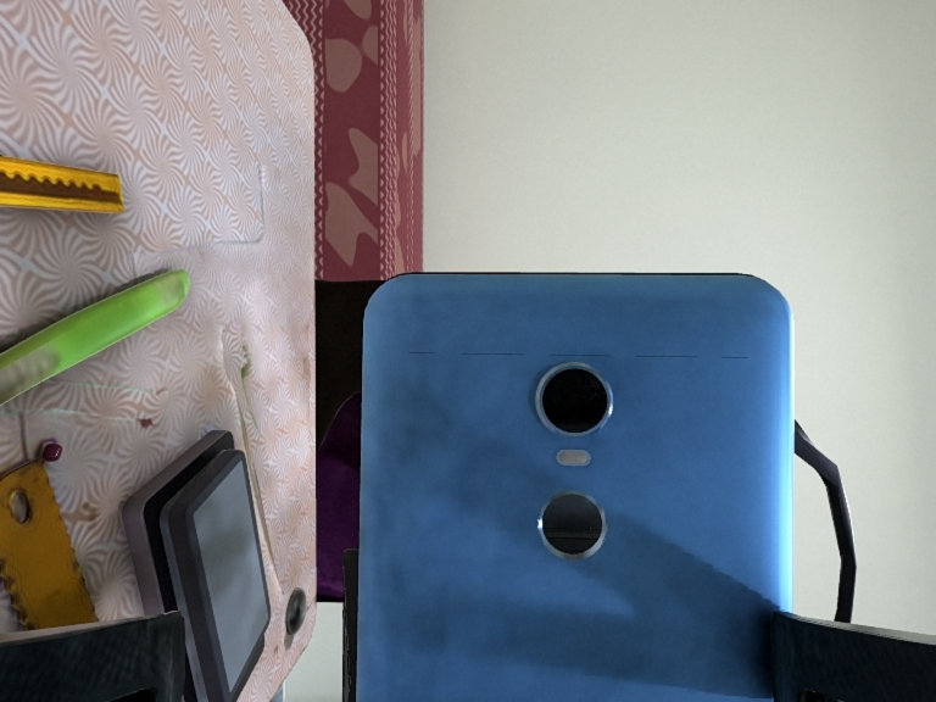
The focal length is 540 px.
Seen from the wrist camera, the blue slab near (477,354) sits off the gripper axis vertically, at 0.048 metres up.
Measured along the approach axis, the fingertips are short of the grey phone near (230,552) by 0.158 metres.
The gap between the jaw tips and the green toothbrush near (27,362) is about 0.153 metres.
Measured at the fingertips, my distance to the yellow box cutter is 0.186 metres.
The approach depth from the fingertips to the blue slab is about 0.005 metres.
Centering the tool tip on the grey phone near (230,552) calls for a sideways translation of 0.108 metres to the left.
